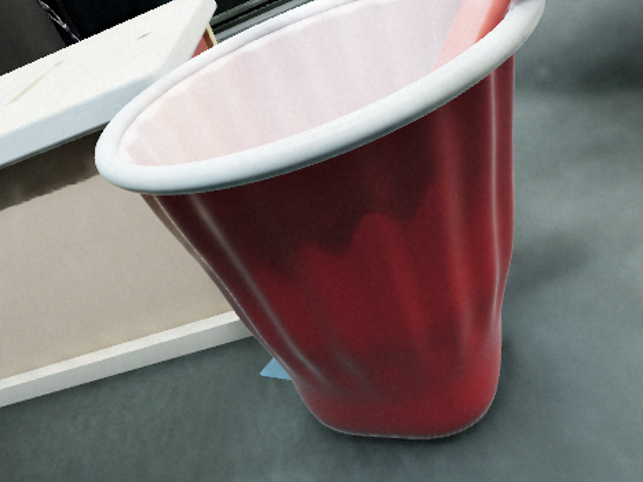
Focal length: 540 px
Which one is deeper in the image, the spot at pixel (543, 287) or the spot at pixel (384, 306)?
spot at pixel (543, 287)

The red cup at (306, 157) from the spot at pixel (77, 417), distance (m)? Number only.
0.187

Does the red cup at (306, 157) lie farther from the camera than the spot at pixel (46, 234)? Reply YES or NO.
NO

